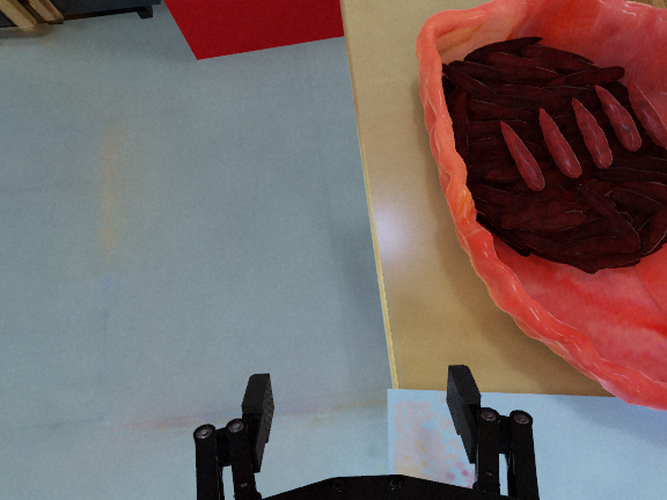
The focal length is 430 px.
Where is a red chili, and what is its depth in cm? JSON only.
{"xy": [527, 171], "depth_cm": 26.3}
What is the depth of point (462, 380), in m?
0.163
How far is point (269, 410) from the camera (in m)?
0.167
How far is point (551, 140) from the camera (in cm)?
26.8
